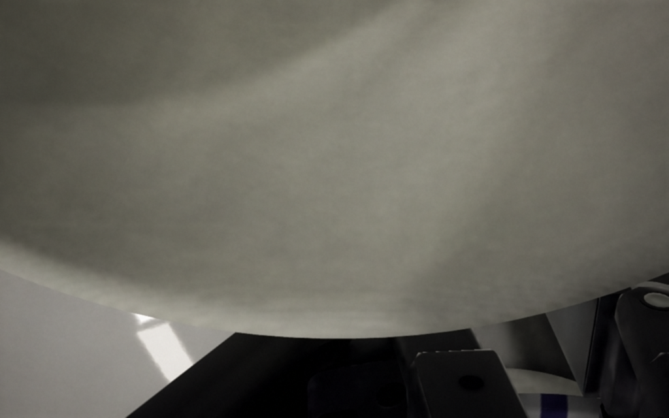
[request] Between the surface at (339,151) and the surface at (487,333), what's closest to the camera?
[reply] the surface at (339,151)
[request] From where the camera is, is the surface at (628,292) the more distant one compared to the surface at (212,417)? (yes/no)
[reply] yes
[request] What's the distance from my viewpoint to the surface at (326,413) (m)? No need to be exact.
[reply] 0.12 meters
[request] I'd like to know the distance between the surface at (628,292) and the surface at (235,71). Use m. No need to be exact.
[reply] 0.08 meters
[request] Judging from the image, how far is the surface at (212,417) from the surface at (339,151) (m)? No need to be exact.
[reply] 0.05 meters
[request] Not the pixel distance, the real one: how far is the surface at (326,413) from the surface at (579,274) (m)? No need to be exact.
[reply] 0.08 meters
